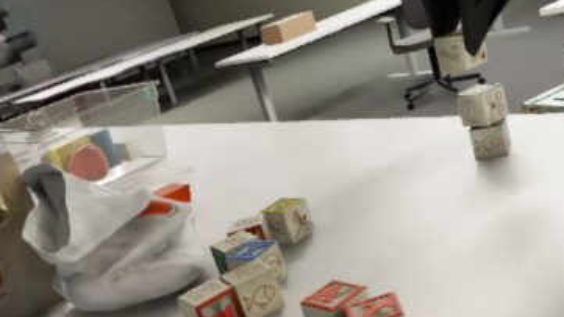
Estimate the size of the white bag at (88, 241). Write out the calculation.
Real span ≈ 14.0 cm
Opposite edges: (23, 226), (202, 269)
Apparent span = √((202 - 23)² + (269 - 226)²) = 184 px
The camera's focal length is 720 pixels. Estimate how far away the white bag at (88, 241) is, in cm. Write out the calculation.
Depth = focal length · real span / apparent span = 720 · 14.0 / 184 = 54.8 cm
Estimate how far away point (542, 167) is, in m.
0.592
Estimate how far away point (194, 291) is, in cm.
49.4
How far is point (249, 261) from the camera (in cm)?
51.9
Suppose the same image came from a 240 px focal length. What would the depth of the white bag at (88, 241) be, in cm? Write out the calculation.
Depth = focal length · real span / apparent span = 240 · 14.0 / 184 = 18.3 cm
